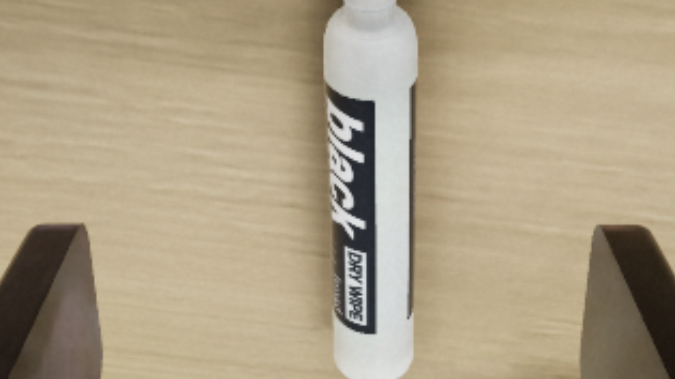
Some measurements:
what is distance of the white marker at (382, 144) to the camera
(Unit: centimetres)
19.7 cm
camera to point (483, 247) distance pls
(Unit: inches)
9.5 in
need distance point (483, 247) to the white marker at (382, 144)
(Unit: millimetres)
53 mm
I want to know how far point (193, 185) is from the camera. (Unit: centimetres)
23.0 cm
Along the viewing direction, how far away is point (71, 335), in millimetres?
123 mm
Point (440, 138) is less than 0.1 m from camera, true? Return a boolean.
false
